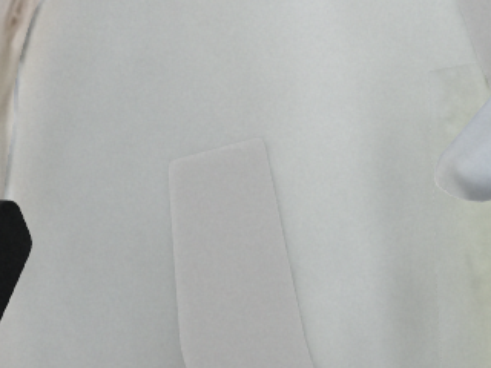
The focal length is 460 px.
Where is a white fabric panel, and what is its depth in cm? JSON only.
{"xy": [246, 249], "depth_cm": 28.7}
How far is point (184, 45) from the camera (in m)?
0.32
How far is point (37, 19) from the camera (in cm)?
32.4
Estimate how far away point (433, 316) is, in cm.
28.1
